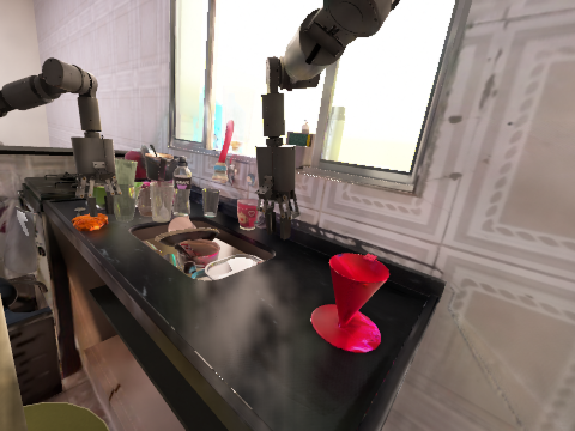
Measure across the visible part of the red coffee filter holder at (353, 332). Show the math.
True size ≈ 17.6 cm
Edges: (343, 349), (355, 253)
Size in pixels = √((355 − 343)² + (349 − 253)²) = 97 px
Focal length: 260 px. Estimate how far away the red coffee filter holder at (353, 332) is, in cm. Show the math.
Distance = focal length × true size ÷ size in pixels = 260 × 17.6 ÷ 97 = 47.2 cm
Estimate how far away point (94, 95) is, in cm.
68.6
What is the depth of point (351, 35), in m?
0.284
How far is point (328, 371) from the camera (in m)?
0.398
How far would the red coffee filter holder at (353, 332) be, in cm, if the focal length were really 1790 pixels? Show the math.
Distance = focal length × true size ÷ size in pixels = 1790 × 17.6 ÷ 97 = 324.8 cm
